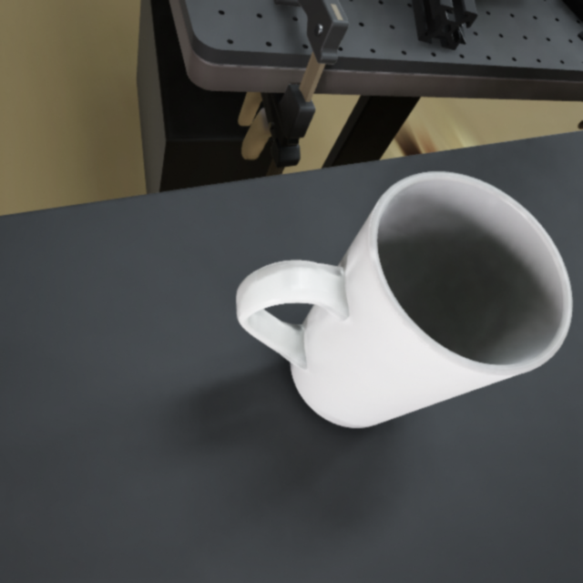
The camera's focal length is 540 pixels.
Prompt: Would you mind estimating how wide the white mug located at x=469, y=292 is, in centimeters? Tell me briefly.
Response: I'd say 7.2 cm.

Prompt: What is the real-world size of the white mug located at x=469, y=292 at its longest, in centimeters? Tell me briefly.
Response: Looks like 13.7 cm.

